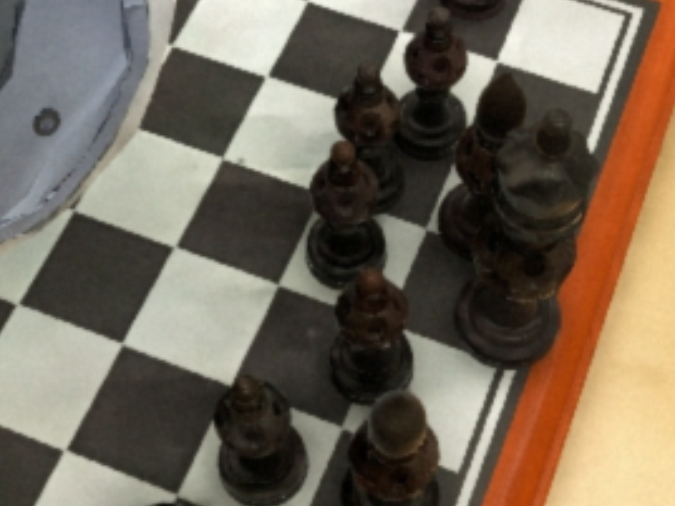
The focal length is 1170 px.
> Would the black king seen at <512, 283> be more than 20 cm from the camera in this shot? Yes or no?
Yes
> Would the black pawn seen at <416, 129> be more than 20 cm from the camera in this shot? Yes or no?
Yes
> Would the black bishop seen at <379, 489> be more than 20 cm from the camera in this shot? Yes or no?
Yes
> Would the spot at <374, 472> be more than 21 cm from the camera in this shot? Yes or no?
Yes
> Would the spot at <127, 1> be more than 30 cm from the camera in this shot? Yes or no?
No
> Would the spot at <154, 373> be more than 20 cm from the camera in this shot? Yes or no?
Yes
